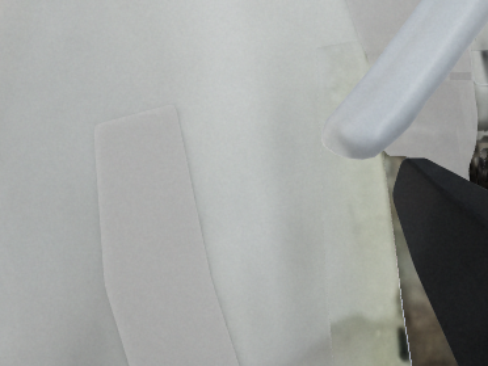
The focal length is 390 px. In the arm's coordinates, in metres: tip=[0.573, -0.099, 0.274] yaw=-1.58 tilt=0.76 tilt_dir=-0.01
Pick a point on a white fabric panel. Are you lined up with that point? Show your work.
White fabric panel: at (160, 200)
Where the gripper would land if lowered straight down: (207, 207)
Offset right in the picture ≈ -0.034 m
Offset up in the picture ≈ 0.005 m
Picture right, in the arm's axes = (cos(yaw), sin(yaw)) = (cos(-1.58), sin(-1.58)) = (-0.009, -1.000)
Picture up, in the arm's axes = (-sin(yaw), cos(yaw)) = (1.000, -0.009)
Move = offset right * picture right + offset up * picture up = -0.034 * (-0.009, -1.000) + 0.005 * (1.000, -0.009) = (0.005, 0.034) m
Target = tip + move = (0.573, -0.099) + (0.005, 0.034) = (0.578, -0.065) m
Distance to move = sqrt(0.005^2 + 0.034^2) = 0.034 m
Lined up (within 0.02 m)? 0.034 >= 0.02, so no
